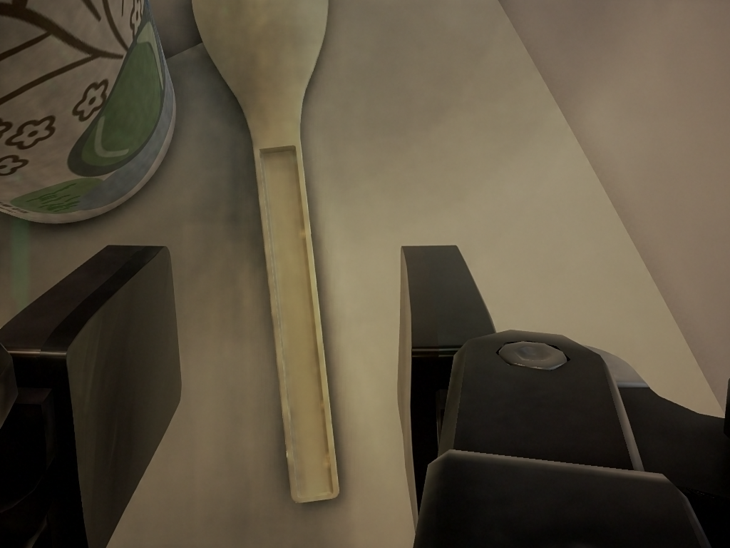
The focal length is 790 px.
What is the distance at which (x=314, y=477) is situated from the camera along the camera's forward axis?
0.183 meters

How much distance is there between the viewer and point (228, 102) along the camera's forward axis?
0.206 metres

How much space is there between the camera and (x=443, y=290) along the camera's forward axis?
0.082 m

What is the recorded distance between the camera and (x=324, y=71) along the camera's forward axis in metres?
0.208

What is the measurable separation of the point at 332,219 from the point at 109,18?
0.264 feet

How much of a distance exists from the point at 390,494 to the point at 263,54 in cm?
11.3

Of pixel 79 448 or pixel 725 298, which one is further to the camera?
pixel 725 298

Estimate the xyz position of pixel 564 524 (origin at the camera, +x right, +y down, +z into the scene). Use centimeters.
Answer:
(0.8, 1.0, 3.2)

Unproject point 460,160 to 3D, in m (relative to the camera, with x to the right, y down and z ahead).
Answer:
(0.025, -0.029, 0.205)

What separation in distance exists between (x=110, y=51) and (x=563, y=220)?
11.6cm

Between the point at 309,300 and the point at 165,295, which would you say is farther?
the point at 309,300

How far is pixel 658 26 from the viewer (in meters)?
0.214

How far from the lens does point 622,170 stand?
20.8 centimetres

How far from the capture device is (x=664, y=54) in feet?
0.698

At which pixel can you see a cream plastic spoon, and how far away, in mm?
(264, 81), 201 mm

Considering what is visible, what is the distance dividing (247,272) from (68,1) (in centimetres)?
9.1

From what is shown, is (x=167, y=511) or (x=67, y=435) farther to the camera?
(x=167, y=511)

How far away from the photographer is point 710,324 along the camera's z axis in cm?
20.2
